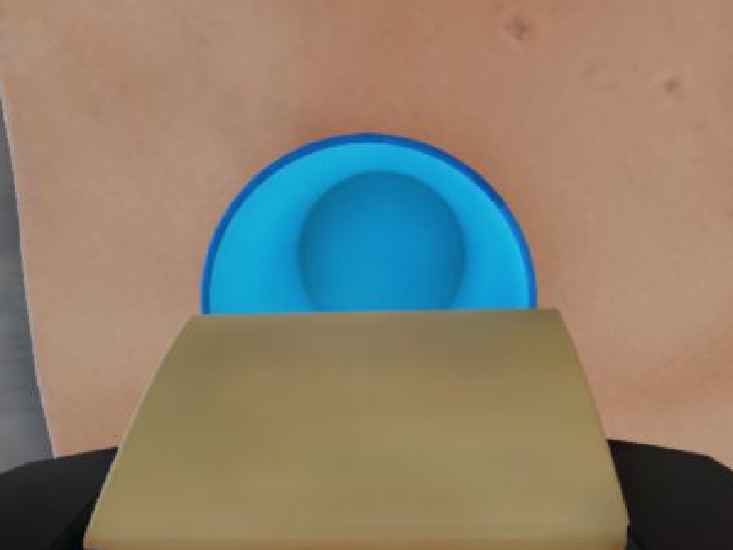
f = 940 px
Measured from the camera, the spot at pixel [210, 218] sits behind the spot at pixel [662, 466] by 10 centimeters.
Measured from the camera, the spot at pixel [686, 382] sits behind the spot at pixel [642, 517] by 11 centimeters.
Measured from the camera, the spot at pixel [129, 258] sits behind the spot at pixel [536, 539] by 11 centimeters.
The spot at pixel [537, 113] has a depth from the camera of 17 centimeters.
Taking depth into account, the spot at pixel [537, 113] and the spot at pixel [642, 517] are 11 centimeters apart.
